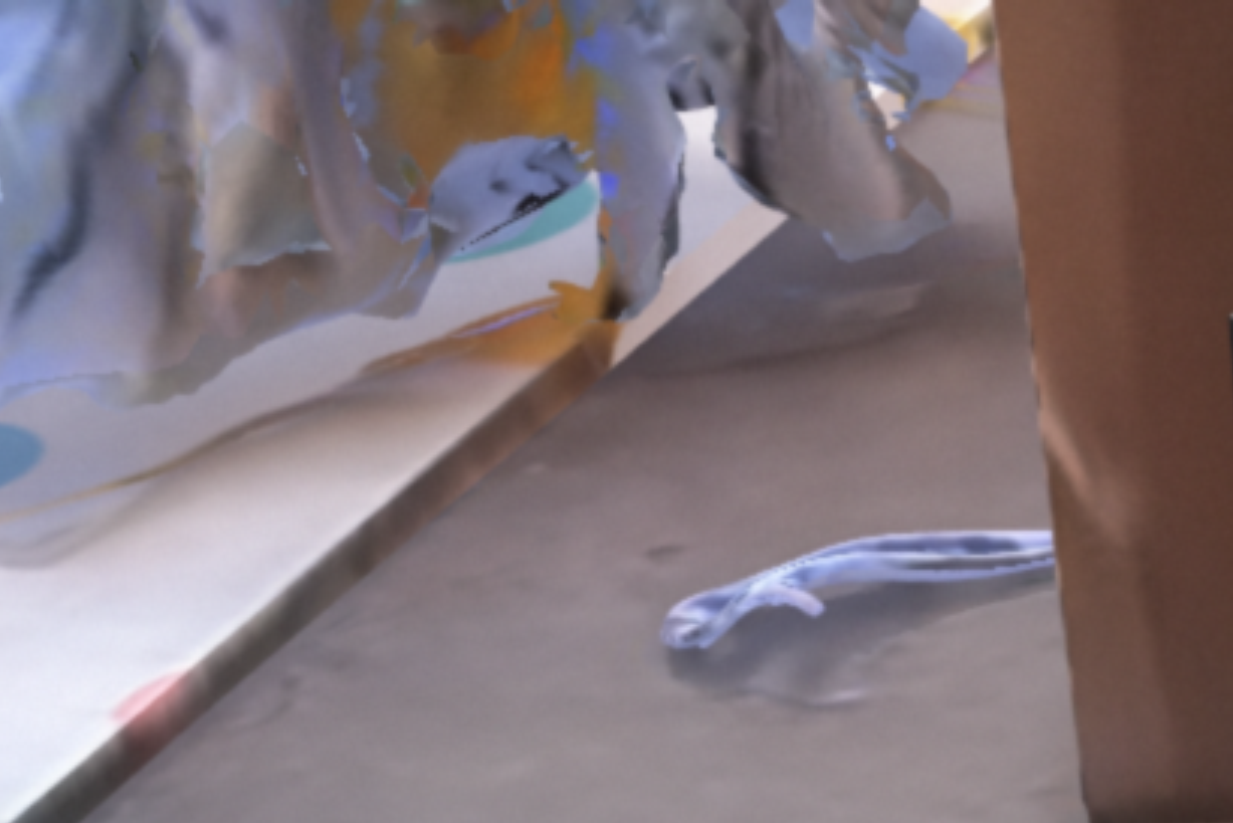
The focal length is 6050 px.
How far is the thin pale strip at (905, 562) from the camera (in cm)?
140.8
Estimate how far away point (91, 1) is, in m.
1.40
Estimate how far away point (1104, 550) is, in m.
1.19
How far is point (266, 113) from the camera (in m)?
1.39
